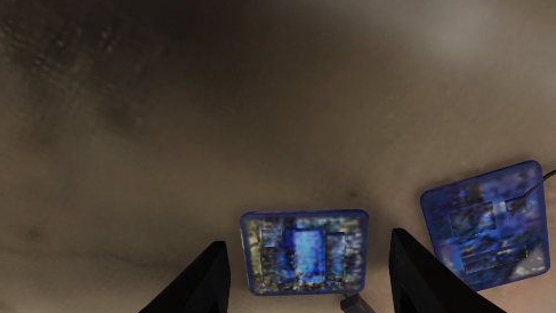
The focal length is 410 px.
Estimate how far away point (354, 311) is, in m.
0.119
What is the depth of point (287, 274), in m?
0.112
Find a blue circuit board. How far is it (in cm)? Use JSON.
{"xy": [270, 249], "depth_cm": 10.8}
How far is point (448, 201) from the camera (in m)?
0.102
